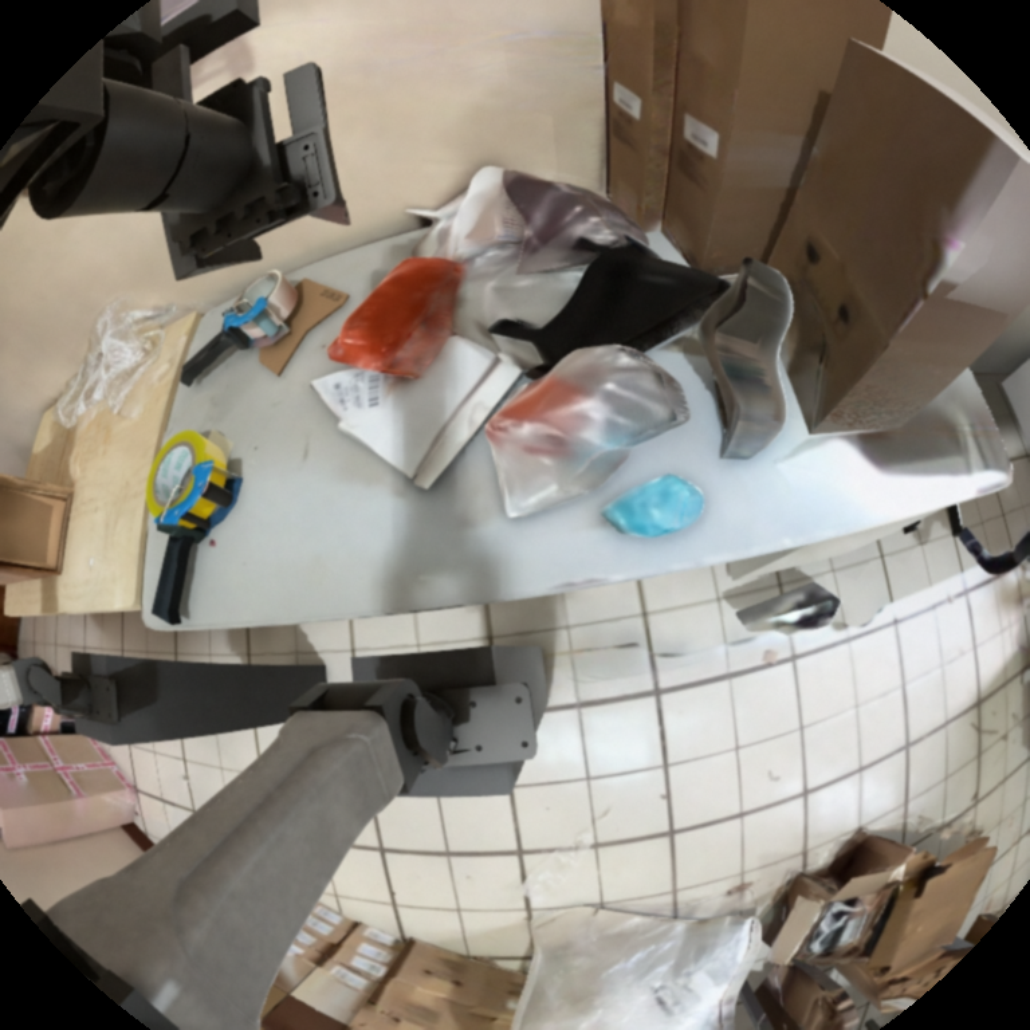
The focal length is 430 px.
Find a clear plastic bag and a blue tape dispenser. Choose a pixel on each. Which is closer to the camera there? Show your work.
Clear plastic bag: pixel (547, 432), depth: about 36.8 cm
Blue tape dispenser: pixel (200, 491), depth: about 40.8 cm
Depths: 36.8 < 40.8
Closer: clear plastic bag
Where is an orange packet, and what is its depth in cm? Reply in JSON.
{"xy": [408, 334], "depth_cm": 44.8}
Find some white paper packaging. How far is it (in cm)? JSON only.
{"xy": [393, 404], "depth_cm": 46.2}
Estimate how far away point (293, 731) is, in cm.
19.2
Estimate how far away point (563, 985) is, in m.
0.559
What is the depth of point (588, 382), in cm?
36.1
